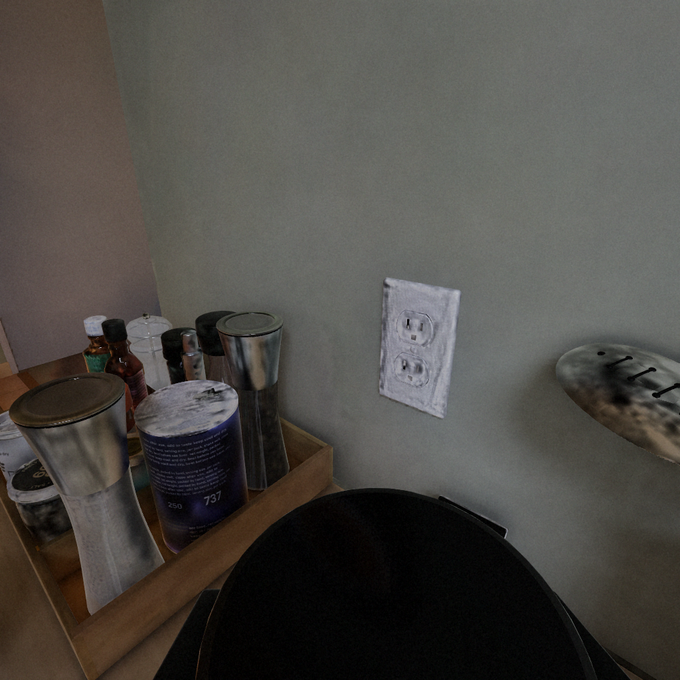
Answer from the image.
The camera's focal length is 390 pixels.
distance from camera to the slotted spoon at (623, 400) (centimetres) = 19
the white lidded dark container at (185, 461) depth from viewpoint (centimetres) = 32
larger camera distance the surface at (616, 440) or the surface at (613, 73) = surface at (616, 440)
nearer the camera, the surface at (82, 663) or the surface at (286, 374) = surface at (82, 663)
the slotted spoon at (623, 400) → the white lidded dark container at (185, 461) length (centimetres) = 30
